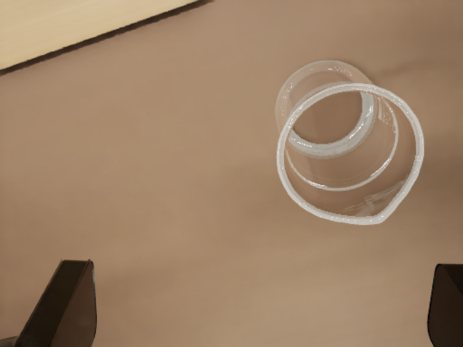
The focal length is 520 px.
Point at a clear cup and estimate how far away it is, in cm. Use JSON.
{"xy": [336, 166], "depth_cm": 19.6}
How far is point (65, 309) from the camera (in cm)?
10.7
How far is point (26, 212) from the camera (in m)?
0.252
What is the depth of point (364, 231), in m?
0.253
